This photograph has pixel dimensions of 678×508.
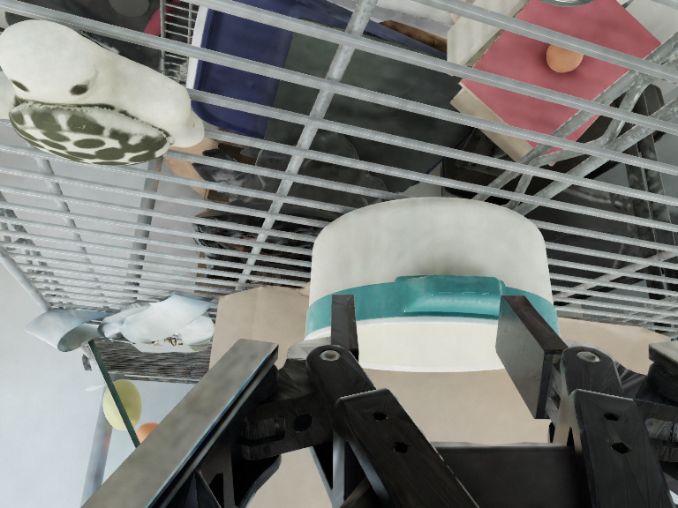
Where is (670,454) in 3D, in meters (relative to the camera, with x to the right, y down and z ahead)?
(0.077, 0.047, 0.116)

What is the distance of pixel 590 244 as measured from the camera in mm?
851

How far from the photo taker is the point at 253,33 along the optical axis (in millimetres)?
630

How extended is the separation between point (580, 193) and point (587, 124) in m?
0.474

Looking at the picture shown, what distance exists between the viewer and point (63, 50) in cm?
11.9

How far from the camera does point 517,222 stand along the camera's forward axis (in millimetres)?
220

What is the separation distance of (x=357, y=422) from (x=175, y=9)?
3.197 feet

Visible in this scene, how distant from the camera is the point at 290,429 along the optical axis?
11.6 cm

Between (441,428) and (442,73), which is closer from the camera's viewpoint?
(441,428)

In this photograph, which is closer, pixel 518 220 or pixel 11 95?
pixel 11 95

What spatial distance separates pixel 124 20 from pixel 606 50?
96.1cm

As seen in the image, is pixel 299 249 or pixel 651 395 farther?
pixel 299 249

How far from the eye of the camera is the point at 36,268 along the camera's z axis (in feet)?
1.100

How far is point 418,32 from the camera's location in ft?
2.066

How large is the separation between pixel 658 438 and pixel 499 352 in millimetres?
54

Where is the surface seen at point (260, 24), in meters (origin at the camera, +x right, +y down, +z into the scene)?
(-0.097, -0.286, 0.615)

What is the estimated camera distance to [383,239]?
8.35 inches

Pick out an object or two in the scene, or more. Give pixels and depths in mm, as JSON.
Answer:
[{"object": "white toy", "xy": [48, 70], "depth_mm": 118}, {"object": "white crumpled material", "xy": [183, 323], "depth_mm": 391}]
